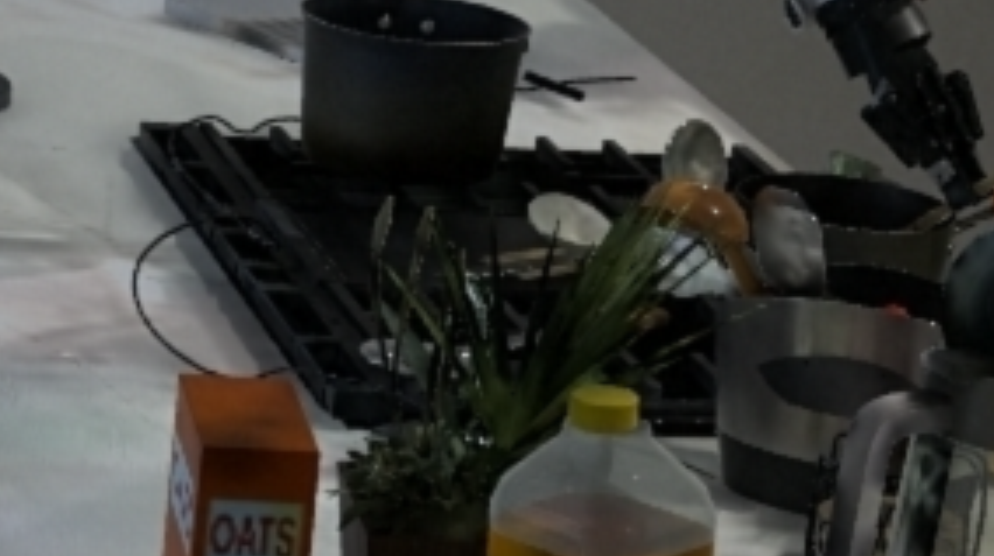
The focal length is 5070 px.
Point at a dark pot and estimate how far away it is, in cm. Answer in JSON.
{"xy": [390, 117], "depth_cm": 413.5}
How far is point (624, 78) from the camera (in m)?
4.761
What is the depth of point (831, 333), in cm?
347.1
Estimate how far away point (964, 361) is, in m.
3.023
